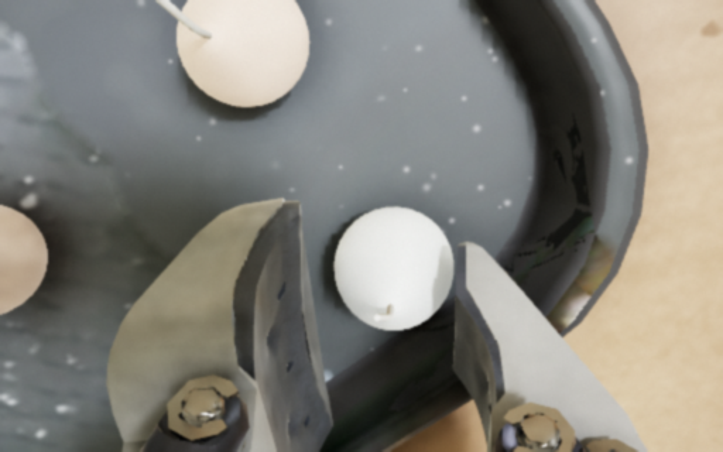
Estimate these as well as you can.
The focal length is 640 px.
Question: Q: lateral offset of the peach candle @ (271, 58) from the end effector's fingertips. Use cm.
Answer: 2.2 centimetres left

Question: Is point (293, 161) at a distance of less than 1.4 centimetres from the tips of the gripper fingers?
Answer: No

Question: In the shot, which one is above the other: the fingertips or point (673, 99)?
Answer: Point (673, 99)

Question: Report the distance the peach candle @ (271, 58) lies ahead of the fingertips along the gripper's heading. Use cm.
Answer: 0.9 centimetres

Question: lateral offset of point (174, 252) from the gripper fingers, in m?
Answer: 0.049 metres left

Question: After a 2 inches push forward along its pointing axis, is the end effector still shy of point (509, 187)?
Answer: No

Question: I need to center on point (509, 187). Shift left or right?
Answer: Right

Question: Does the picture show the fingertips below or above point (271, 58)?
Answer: Below

